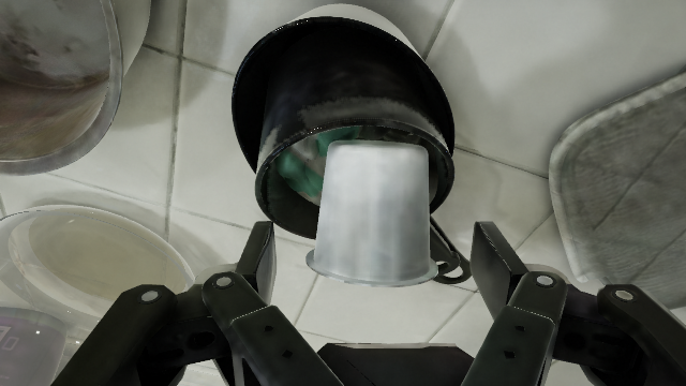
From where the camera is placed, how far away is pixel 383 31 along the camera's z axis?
0.497ft

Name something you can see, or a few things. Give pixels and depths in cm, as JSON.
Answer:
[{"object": "white small cup", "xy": [379, 224], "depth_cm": 14.5}]

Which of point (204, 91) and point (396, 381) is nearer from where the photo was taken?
point (396, 381)

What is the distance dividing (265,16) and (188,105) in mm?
68

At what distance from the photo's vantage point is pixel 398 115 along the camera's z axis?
5.81 inches

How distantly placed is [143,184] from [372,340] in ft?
0.75

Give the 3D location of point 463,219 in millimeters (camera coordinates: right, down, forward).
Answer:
(75, 16, 276)

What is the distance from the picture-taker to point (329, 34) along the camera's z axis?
0.18m

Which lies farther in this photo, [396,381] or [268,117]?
[268,117]

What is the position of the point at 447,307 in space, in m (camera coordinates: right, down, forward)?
(0.081, 0.088, 0.342)

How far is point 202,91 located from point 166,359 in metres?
0.15

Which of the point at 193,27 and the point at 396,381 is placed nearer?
the point at 396,381

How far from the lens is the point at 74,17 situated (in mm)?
206

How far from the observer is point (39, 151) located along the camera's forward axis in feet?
0.65

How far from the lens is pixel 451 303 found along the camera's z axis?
33.8 cm

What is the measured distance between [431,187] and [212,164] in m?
0.14

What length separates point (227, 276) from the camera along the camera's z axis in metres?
0.12

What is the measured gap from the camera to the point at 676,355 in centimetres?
9.5
